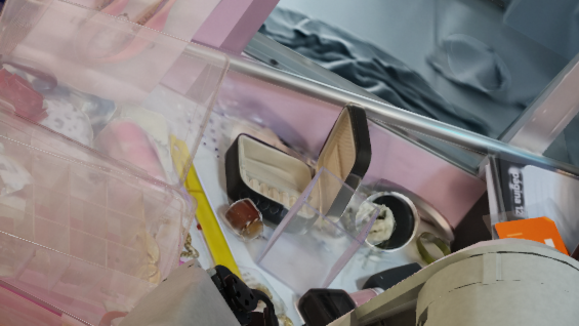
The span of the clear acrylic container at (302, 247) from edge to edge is 0.12 m.
